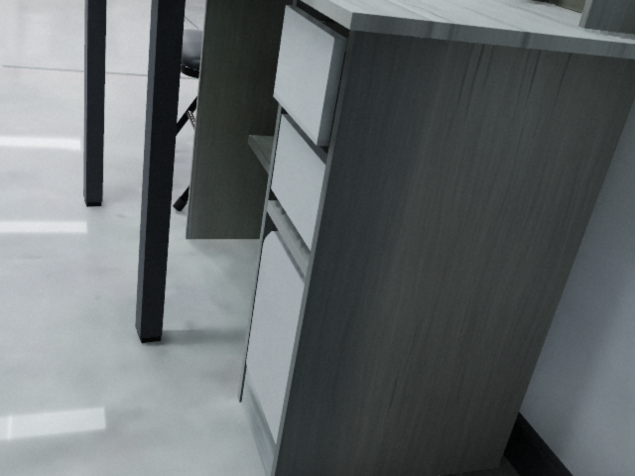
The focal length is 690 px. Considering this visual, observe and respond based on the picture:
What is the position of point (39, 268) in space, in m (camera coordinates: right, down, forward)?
(-0.607, 0.066, 1.512)

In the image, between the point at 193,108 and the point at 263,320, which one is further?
the point at 193,108

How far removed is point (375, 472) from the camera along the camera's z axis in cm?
108.5

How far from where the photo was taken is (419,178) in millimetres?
853

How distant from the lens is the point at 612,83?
874 millimetres

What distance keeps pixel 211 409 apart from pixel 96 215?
0.781m

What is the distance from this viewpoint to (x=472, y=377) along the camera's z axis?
3.445 feet

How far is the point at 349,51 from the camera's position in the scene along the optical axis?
755mm

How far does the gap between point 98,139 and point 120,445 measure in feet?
2.961

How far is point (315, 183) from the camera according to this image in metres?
0.861

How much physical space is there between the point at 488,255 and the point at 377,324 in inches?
7.04

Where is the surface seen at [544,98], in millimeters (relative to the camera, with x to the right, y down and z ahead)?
(279, -172, 853)

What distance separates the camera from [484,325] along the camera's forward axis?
1006mm

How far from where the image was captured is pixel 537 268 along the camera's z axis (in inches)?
38.74

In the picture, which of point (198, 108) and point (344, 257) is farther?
point (198, 108)

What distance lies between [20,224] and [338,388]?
1.050m

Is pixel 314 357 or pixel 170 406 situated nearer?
pixel 314 357

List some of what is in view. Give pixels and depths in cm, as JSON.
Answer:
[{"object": "white desk drawer", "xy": [301, 64], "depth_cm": 86.1}, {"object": "white desk panel", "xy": [276, 290], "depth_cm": 101.5}]
